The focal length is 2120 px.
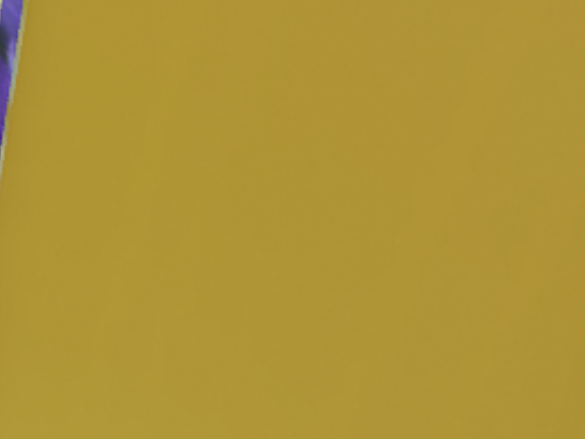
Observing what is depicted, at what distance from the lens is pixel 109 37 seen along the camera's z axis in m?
0.547

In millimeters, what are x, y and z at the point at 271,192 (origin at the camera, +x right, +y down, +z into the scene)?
(-6, -7, 555)

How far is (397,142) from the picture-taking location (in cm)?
51.7

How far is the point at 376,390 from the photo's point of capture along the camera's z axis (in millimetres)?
589

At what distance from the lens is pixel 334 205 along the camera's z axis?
21.48 inches

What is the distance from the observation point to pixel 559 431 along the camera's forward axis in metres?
0.559

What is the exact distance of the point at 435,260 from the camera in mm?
539

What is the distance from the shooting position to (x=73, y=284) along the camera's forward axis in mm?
633

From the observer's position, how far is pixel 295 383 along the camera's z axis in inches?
23.91

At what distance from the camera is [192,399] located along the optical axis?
641 millimetres

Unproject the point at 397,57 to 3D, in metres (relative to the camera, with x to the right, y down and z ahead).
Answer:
(0.024, -0.038, 0.498)
